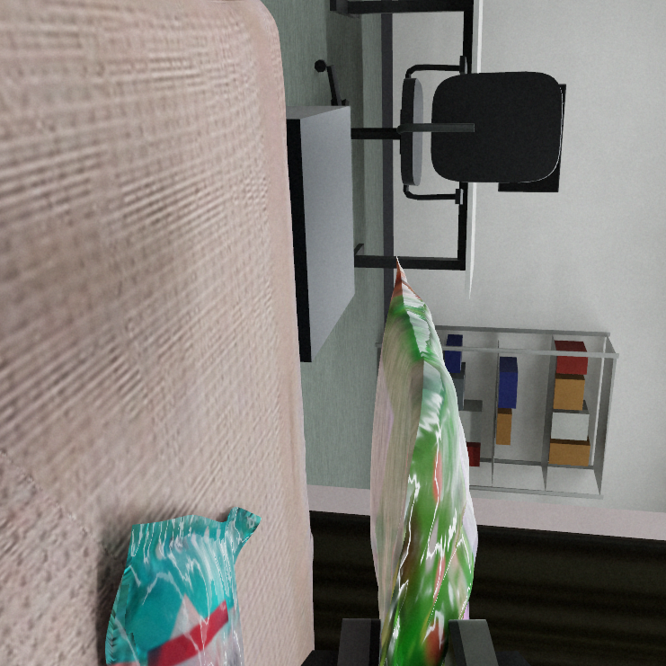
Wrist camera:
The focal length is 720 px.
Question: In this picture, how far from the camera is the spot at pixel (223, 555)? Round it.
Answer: Close to 36 centimeters.

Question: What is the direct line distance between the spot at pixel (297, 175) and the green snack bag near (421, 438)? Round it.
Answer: About 112 centimeters, straight-line.

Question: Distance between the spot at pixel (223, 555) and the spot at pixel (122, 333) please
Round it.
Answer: That's roughly 14 centimeters.

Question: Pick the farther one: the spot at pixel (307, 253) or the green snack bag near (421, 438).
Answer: The spot at pixel (307, 253) is further.

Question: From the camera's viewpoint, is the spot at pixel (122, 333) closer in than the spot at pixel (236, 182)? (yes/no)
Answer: Yes

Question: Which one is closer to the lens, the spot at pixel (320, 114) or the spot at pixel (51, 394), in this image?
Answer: The spot at pixel (51, 394).

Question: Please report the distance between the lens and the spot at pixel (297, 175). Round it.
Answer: Its depth is about 119 centimeters.

